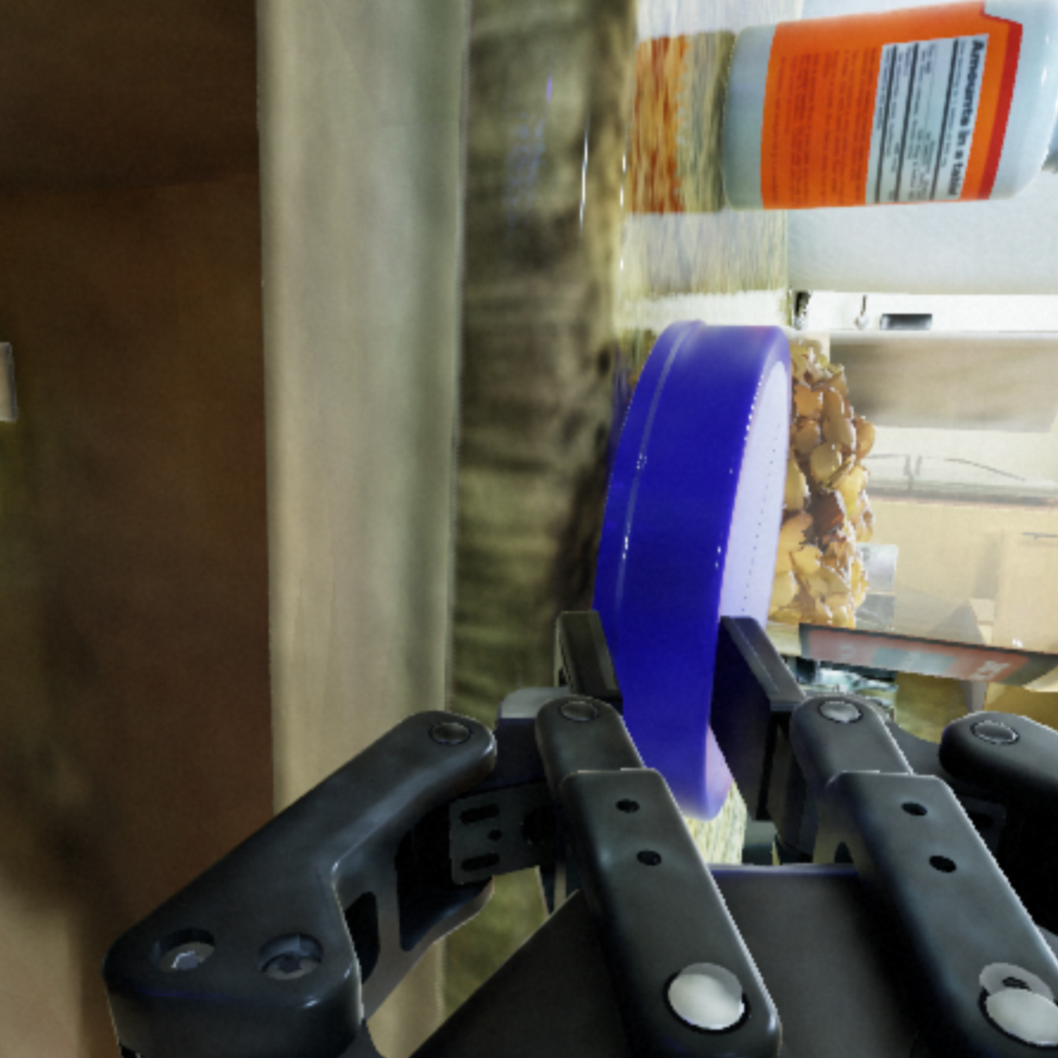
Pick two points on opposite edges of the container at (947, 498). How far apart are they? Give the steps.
True span ≈ 12.6 cm
Opposite edges: (1032, 689), (1034, 331)
Apparent span = √((1034 − 1032)² + (689 − 331)²) = 358 px
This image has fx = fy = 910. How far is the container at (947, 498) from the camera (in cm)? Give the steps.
Depth = focal length × true span ÷ apparent span = 910 × 12.6 ÷ 358 = 32.0 cm
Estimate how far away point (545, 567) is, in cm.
19.9
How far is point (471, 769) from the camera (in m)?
0.117
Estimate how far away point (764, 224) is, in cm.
37.6
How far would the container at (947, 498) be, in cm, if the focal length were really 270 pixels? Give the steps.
Depth = focal length × true span ÷ apparent span = 270 × 12.6 ÷ 358 = 9.5 cm
